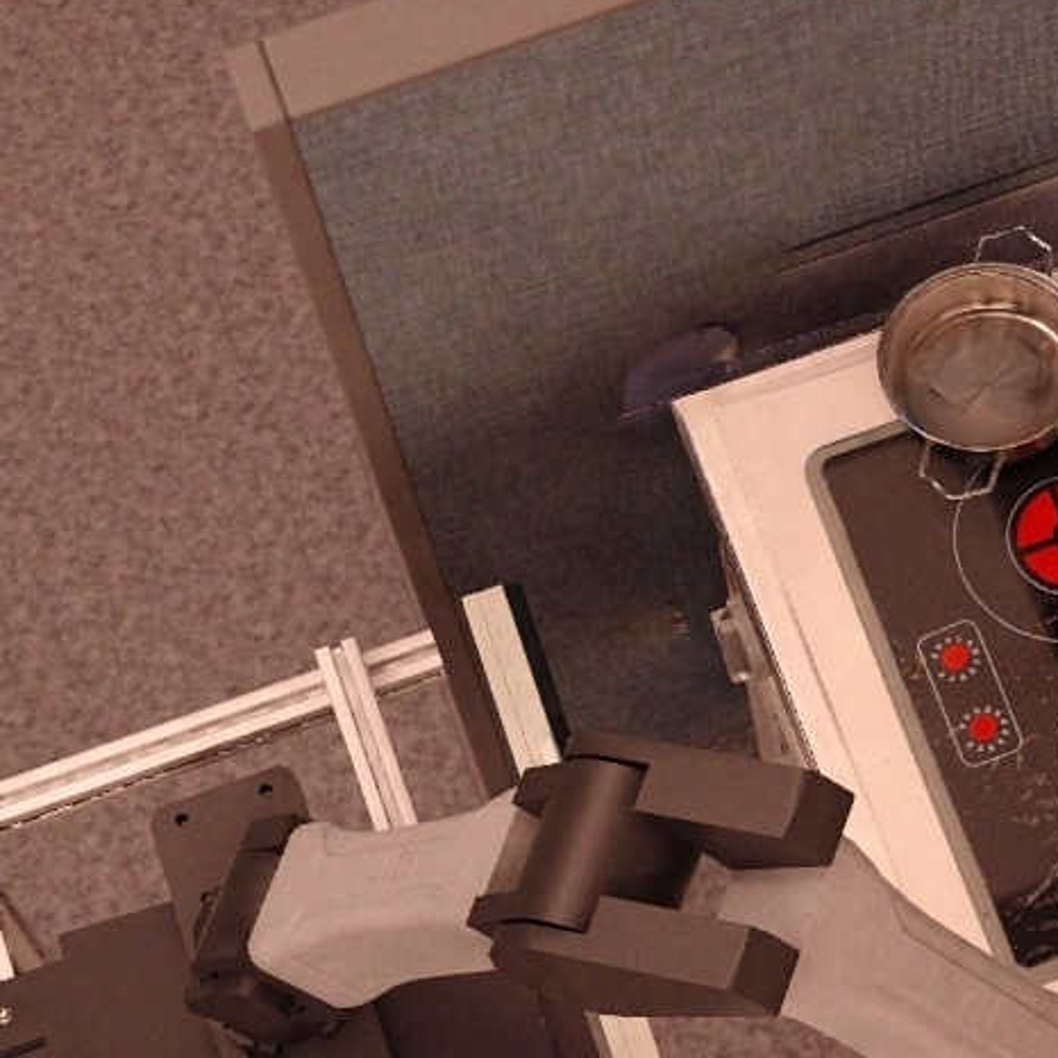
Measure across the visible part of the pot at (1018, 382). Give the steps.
Actual size ≈ 10.0 cm
Edge pixels: (924, 279), (1048, 447)
Size in the image = √((1048 − 924)² + (447 − 279)²) = 209 px
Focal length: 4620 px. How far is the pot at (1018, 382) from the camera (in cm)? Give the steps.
Depth = focal length × actual size / size in the image = 4620 × 10.0 / 209 = 221.1 cm
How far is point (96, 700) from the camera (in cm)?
283.3
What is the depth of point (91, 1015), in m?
2.059
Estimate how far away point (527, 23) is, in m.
1.993
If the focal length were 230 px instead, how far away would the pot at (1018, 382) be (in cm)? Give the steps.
Depth = focal length × actual size / size in the image = 230 × 10.0 / 209 = 11.0 cm
